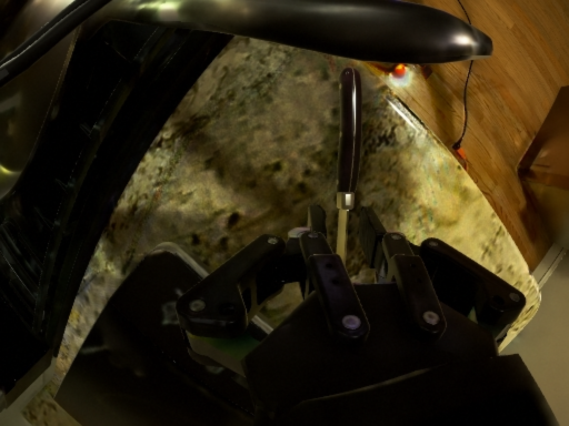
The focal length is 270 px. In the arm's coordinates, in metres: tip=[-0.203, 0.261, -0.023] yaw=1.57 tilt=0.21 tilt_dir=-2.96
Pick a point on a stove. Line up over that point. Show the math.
Stove: pixel (128, 84)
Going straight down, the gripper lands at: (334, 210)
Error right in the picture ≈ -0.151 m
Error up in the picture ≈ 0.092 m
Picture right, in the arm's axes = (cos(yaw), sin(yaw)) = (cos(1.57), sin(1.57)) = (0.001, 1.000)
Picture up, in the arm's axes = (-sin(yaw), cos(yaw)) = (-1.000, 0.001)
Move = error right · picture right + error up · picture up = -0.151 · (0.001, 1.000) + 0.092 · (-1.000, 0.001) = (-0.092, -0.151) m
Target = tip + move = (-0.203, 0.261) + (-0.092, -0.151) = (-0.295, 0.110) m
Distance to move = √((-0.092)² + (-0.151)²) = 0.177 m
Already lined up (within 0.02 m)? 0.177 ≥ 0.02, so no
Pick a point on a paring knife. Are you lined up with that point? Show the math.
Paring knife: pixel (345, 183)
Going straight down, the gripper lands at: (334, 210)
Error right in the picture ≈ 0.004 m
Error up in the picture ≈ 0.022 m
Picture right, in the arm's axes = (cos(yaw), sin(yaw)) = (cos(1.57), sin(1.57)) = (0.001, 1.000)
Picture up, in the arm's axes = (-sin(yaw), cos(yaw)) = (-1.000, 0.001)
Move = error right · picture right + error up · picture up = 0.004 · (0.001, 1.000) + 0.022 · (-1.000, 0.001) = (-0.022, 0.004) m
Target = tip + move = (-0.203, 0.261) + (-0.022, 0.004) = (-0.225, 0.265) m
Distance to move = √((-0.022)² + 0.004²) = 0.022 m
Lined up (within 0.02 m)? 0.022 ≥ 0.02, so no
